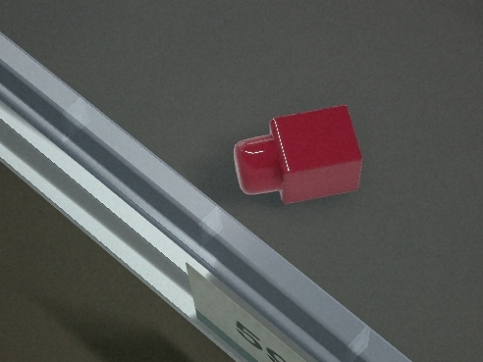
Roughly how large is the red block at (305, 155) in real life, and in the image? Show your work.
True span: about 5.9 cm
Edges: (235, 169), (358, 145)
Apparent span = sqrt((358 - 235)^2 + (169 - 145)^2) = 125 px
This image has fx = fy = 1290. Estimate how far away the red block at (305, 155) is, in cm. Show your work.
Depth = focal length * true span / apparent span = 1290 * 5.9 / 125 = 60.9 cm
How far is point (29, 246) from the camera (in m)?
0.623
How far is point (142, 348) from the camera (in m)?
0.598
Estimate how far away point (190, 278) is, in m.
0.532
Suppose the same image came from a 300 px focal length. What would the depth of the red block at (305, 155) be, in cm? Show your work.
Depth = focal length * true span / apparent span = 300 * 5.9 / 125 = 14.2 cm
